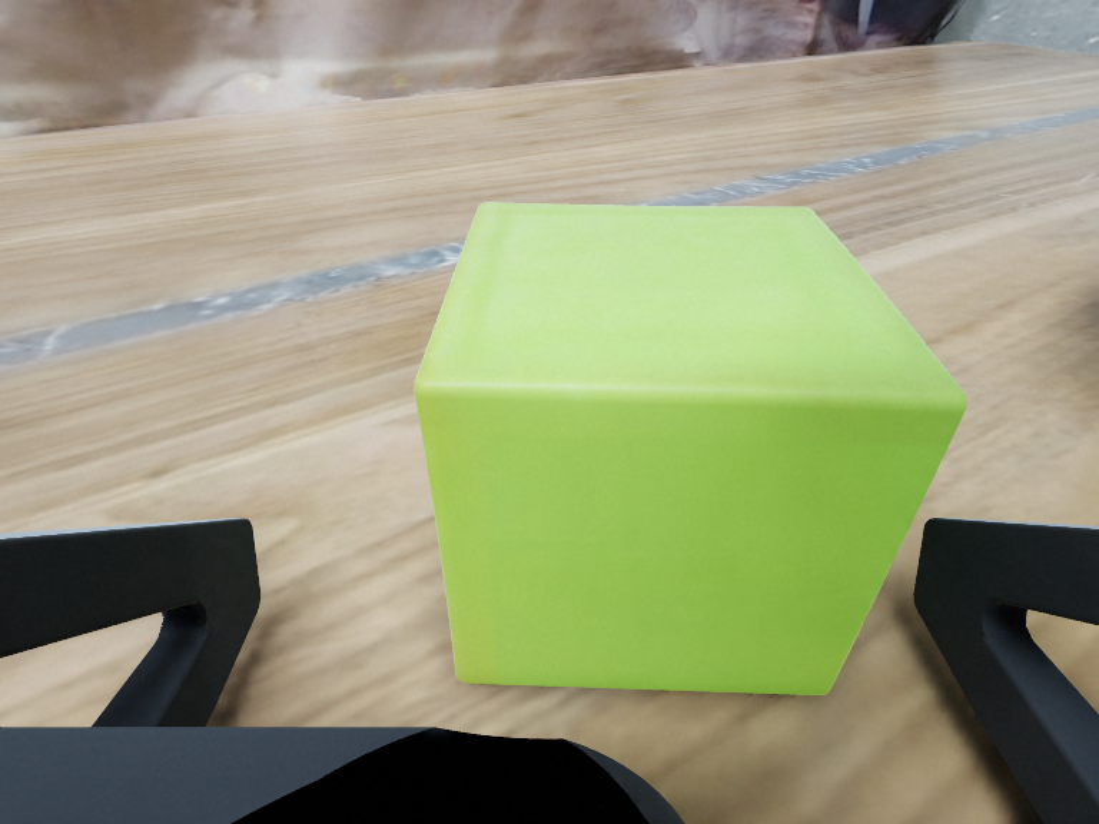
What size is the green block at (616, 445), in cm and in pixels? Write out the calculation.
Actual size: about 5.4 cm
Opposite edges: (422, 441), (944, 454)
Size in pixels = sqrt((944 - 422)^2 + (454 - 441)^2) = 522 px
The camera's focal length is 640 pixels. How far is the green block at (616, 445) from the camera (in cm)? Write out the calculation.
Depth = focal length * actual size / size in pixels = 640 * 5.4 / 522 = 6.6 cm
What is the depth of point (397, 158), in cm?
31.8
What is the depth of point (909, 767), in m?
0.085
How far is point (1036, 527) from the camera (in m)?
0.073
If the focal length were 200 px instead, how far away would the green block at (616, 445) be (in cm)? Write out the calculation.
Depth = focal length * actual size / size in pixels = 200 * 5.4 / 522 = 2.1 cm
